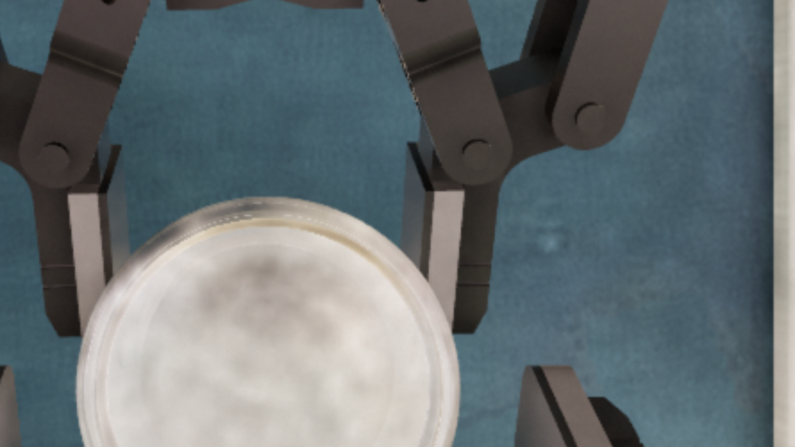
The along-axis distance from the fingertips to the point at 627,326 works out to 4.9 inches.
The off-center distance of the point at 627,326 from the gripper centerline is 4.5 inches to the right.
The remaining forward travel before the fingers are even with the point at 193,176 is 5.6 inches.
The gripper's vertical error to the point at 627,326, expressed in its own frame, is 2.6 inches down.
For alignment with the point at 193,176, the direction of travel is left.
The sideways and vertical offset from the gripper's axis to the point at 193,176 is 0.8 inches to the left and 0.9 inches down.
